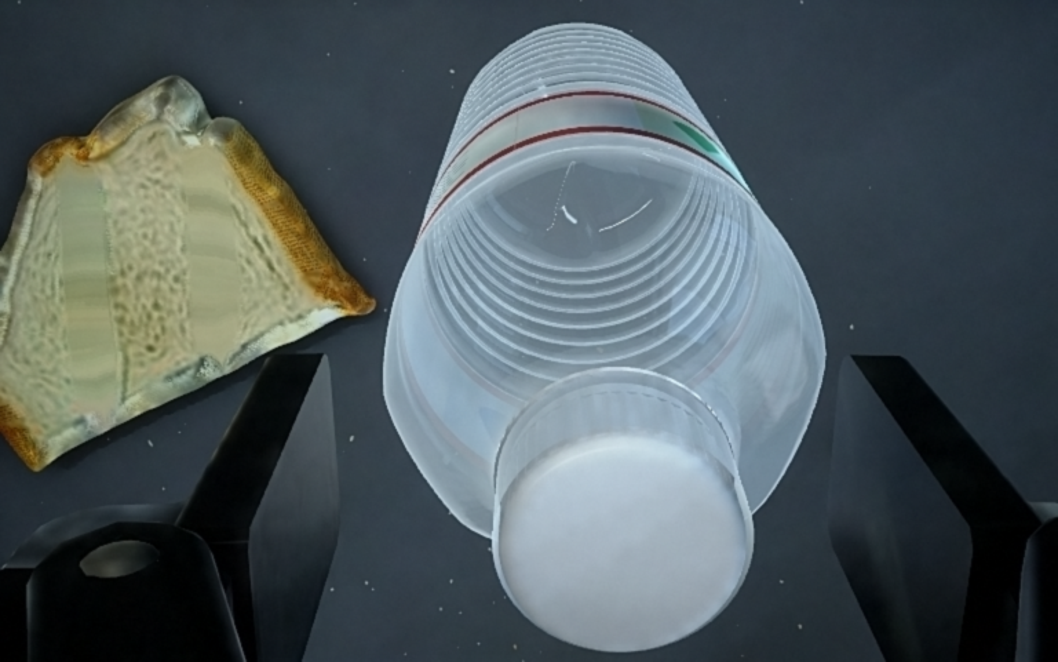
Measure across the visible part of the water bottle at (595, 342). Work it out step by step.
Actual span ≈ 5.6 cm
Endpoints: (414, 461), (774, 226)
Apparent span = √((774 − 414)² + (461 − 226)²) = 430 px
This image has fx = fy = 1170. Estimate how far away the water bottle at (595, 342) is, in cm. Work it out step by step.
Depth = focal length × actual span / apparent span = 1170 × 5.6 / 430 = 15.2 cm
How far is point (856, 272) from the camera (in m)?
0.313
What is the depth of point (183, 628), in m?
0.070
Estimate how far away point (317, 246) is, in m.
0.304
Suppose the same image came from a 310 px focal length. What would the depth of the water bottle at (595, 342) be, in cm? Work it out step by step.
Depth = focal length × actual span / apparent span = 310 × 5.6 / 430 = 4.0 cm
